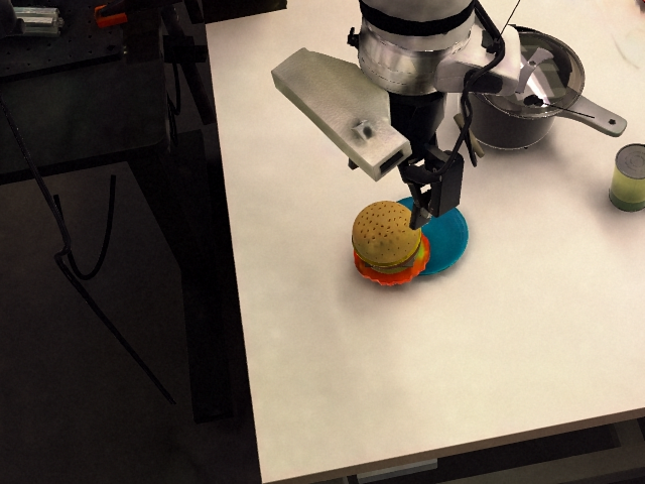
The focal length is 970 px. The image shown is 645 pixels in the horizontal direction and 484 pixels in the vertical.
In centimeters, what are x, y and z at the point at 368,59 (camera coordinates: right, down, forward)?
(3.6, -14.4, 76.9)

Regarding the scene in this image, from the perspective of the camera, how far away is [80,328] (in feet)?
6.27

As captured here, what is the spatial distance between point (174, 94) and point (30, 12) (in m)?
1.03

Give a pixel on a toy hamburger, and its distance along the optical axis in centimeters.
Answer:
(380,259), 95.3 centimeters

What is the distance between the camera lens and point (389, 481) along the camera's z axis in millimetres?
1670

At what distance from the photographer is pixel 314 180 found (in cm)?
107.9

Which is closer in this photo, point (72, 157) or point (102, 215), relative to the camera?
point (72, 157)

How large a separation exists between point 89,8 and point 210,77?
3.347ft

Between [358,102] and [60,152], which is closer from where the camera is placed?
[358,102]

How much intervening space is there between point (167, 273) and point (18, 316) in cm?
31.0

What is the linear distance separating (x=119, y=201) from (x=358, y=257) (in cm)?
116.8

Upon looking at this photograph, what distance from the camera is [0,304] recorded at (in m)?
1.97

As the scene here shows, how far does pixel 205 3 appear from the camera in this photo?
1.25 m

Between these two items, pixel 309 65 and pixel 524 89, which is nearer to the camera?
pixel 309 65

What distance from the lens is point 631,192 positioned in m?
0.97

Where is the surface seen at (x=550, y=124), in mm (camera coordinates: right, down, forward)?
(246, -126, 1042)

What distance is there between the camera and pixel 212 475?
5.632 feet

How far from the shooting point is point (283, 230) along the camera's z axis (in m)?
1.05
